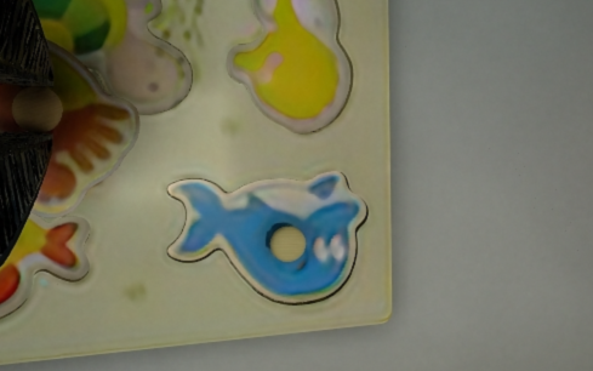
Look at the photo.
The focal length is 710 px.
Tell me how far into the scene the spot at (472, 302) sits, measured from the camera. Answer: 29.7 cm
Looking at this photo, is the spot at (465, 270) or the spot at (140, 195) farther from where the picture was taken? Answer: The spot at (465, 270)
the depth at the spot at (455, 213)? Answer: 29.1 cm
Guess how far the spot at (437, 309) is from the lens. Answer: 29.3 cm
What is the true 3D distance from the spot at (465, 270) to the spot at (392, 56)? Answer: 9.4 cm
